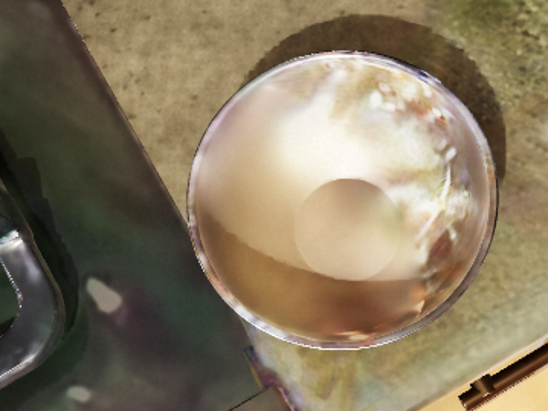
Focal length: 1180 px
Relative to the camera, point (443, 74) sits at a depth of 0.544 meters.
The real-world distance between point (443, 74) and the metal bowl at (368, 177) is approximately 0.061 meters.
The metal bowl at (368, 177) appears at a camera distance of 0.533 meters.
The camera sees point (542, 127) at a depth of 0.532 meters.
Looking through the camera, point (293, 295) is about 0.513 meters away.
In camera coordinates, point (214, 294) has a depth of 0.528 meters.
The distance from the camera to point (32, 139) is 0.556 meters.
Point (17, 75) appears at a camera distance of 0.566 meters.
